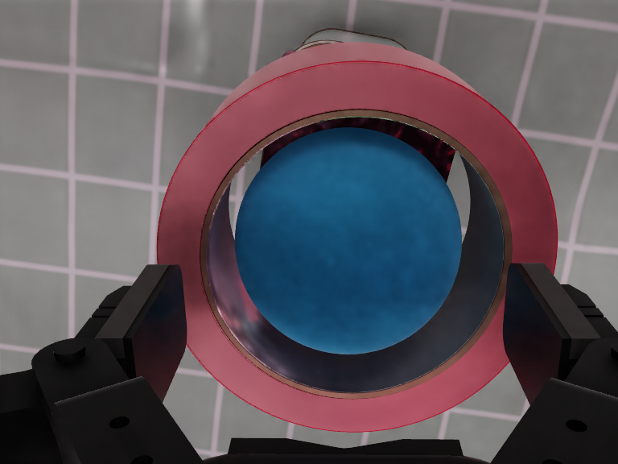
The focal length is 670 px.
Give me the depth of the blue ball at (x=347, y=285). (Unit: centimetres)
approximately 15.3 centimetres
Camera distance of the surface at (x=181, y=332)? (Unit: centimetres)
approximately 15.3 centimetres
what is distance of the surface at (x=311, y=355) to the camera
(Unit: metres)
approximately 0.196 metres
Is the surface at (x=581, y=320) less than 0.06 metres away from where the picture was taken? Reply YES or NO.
NO
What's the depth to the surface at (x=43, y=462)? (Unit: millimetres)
approximately 109 millimetres
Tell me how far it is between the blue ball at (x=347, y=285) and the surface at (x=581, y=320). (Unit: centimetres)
approximately 5.2 centimetres
